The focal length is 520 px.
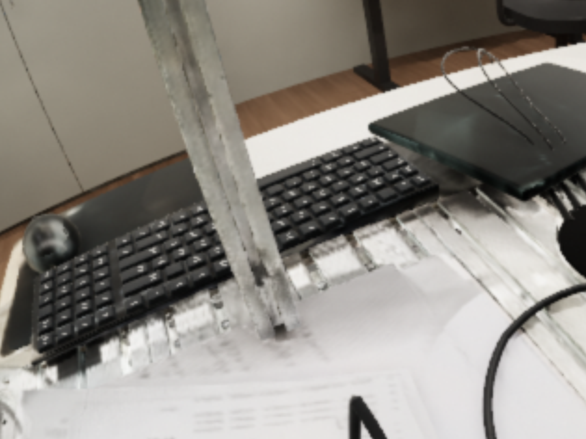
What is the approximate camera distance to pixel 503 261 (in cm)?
36.0

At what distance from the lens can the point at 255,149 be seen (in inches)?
24.80

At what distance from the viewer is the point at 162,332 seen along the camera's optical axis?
1.266ft

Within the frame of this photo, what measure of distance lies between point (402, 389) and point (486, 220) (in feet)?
0.59

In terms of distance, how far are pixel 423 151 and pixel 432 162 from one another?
0.116 feet

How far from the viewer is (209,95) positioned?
257 millimetres

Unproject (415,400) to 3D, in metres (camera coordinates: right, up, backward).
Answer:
(0.069, -0.102, -0.276)

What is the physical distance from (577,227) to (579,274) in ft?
0.17

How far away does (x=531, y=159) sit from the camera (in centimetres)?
42.6

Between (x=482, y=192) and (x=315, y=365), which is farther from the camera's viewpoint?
(x=482, y=192)

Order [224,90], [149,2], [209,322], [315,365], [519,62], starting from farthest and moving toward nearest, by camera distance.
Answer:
[519,62]
[209,322]
[315,365]
[224,90]
[149,2]

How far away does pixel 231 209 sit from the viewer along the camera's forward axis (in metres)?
0.30

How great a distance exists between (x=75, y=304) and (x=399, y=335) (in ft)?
0.92

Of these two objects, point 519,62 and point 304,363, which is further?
point 519,62

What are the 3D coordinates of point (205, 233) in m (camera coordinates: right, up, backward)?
(-0.079, -0.012, -0.466)

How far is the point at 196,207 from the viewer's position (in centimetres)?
50.3

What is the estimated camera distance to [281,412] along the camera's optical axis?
0.946ft
